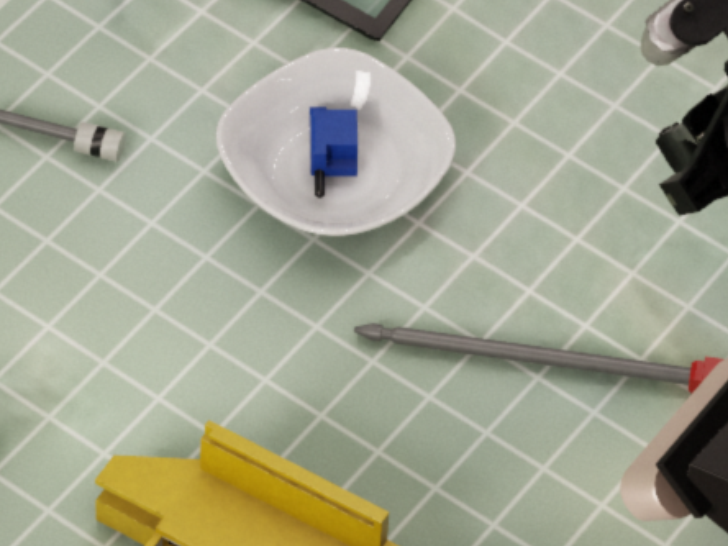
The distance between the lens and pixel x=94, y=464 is 2.39 m.
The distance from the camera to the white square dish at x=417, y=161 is 2.51 m.
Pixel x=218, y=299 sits 2.46 m from the camera.
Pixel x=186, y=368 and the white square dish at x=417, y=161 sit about 0.19 m from each other.
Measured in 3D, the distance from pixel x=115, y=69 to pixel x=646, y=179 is 0.32 m.
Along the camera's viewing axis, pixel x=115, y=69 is 2.56 m out.
